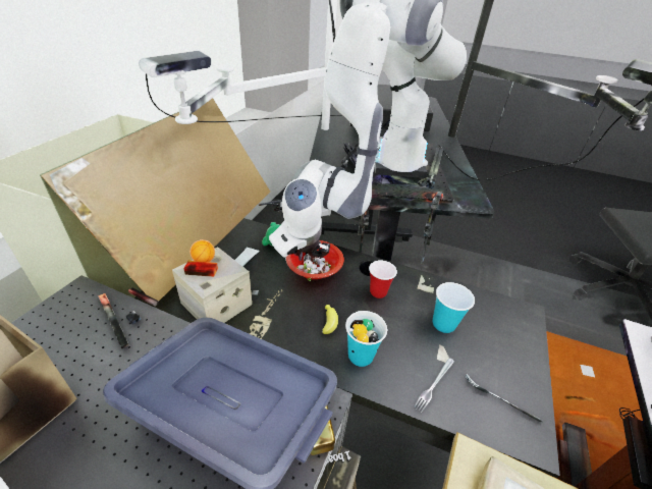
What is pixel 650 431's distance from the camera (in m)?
0.920

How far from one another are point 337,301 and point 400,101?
0.623 m

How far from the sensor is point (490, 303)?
1.102 meters

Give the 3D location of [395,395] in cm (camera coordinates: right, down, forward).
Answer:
(16.1, 34.8, 85.2)

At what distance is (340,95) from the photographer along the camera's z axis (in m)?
0.744

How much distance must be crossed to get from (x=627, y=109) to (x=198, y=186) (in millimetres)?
1235

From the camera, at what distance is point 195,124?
121.1 centimetres

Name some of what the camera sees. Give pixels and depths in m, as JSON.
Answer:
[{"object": "wooden cube", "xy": [218, 306], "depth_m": 0.937}, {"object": "red block", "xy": [209, 271], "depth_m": 0.929}, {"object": "bin lid", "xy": [196, 404], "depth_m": 0.651}, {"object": "empty blue cup", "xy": [445, 322], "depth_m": 0.970}]

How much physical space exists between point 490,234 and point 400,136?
1.788 metres

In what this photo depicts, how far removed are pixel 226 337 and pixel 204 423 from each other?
0.218 metres

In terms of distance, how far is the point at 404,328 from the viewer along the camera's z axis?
39.67 inches

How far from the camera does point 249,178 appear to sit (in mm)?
1372

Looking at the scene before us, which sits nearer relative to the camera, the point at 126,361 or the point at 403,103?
the point at 126,361

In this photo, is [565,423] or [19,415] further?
[565,423]

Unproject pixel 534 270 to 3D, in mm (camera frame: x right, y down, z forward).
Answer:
(1336, 167, 2374)

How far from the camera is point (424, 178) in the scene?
1.248 m

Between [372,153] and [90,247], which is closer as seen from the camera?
[372,153]

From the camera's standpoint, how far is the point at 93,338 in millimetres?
832
